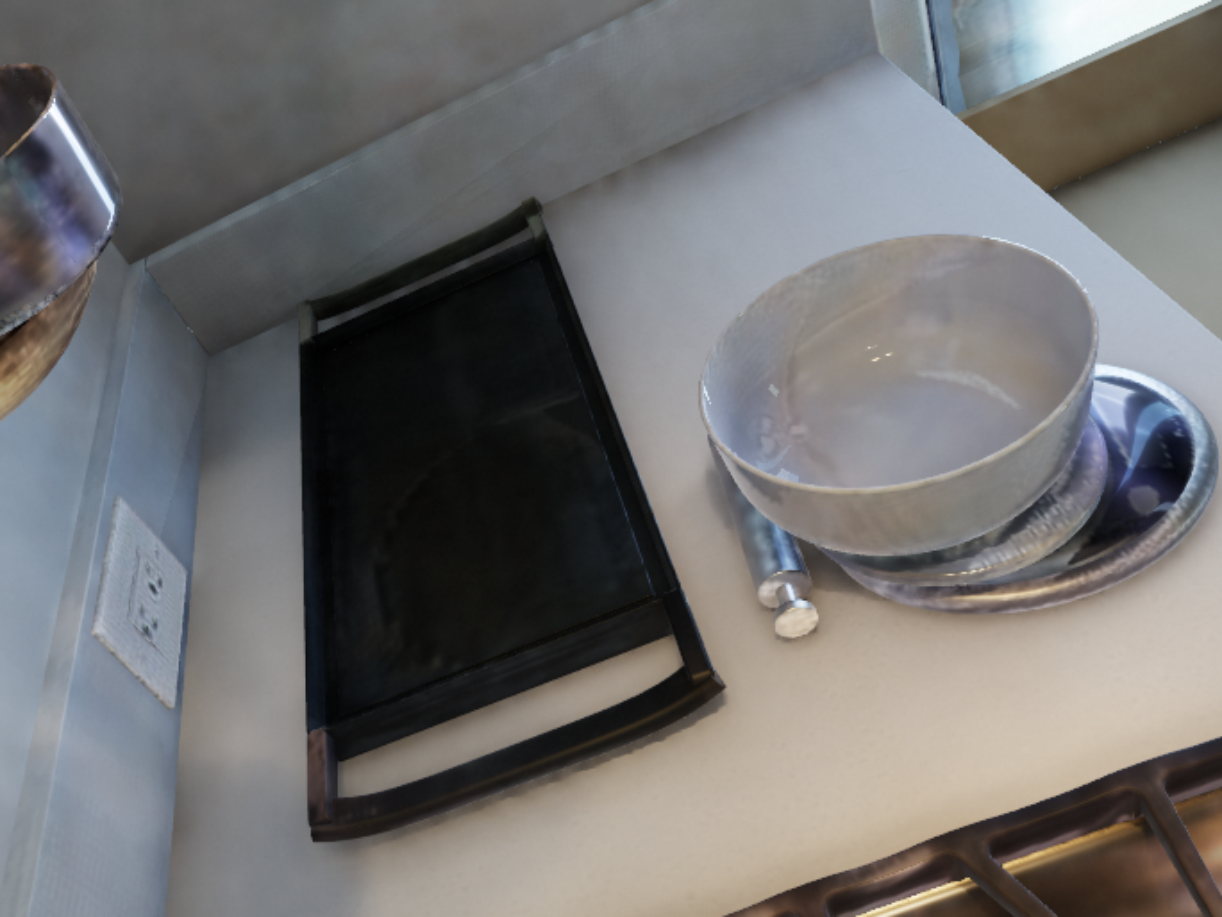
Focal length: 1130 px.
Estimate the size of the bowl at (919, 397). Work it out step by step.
Actual span ≈ 17.5 cm
Opposite edges: (698, 395), (1091, 395)
Apparent span = 1091 - 698 = 393 px
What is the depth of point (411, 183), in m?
0.939
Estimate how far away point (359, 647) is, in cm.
65.2
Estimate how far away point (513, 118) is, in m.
0.917
